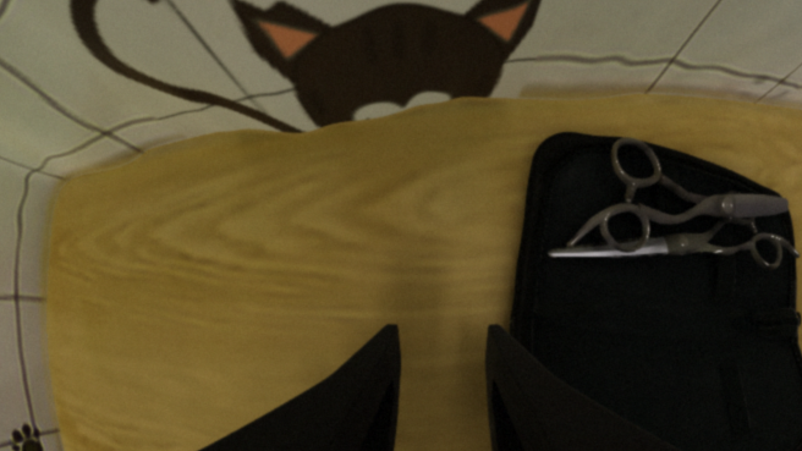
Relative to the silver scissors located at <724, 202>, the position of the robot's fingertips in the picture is lower.
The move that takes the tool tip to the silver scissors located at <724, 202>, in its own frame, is 15 centimetres to the right, 2 centimetres up and 7 centimetres forward.
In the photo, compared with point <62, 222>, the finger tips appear lower.
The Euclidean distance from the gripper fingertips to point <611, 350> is 10 centimetres.
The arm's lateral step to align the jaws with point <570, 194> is 7 centimetres to the right.
